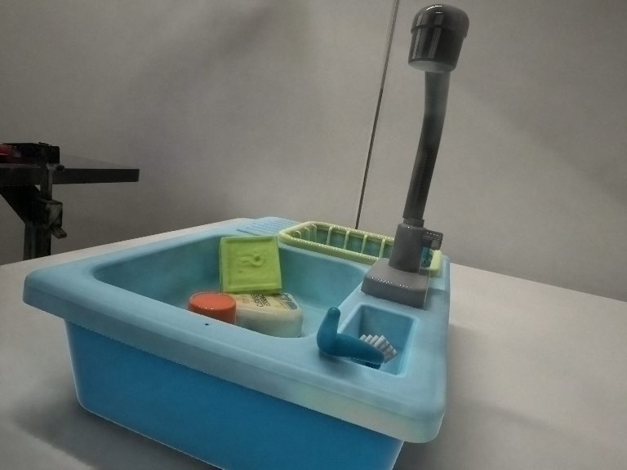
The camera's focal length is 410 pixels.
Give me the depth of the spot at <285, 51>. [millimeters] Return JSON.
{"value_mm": 1021}
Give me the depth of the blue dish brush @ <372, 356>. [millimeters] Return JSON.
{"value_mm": 227}
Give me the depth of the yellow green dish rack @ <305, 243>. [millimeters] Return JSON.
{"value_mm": 438}
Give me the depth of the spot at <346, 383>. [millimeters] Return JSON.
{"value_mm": 194}
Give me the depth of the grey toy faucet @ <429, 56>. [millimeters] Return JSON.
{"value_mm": 227}
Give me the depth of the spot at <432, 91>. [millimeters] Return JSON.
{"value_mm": 288}
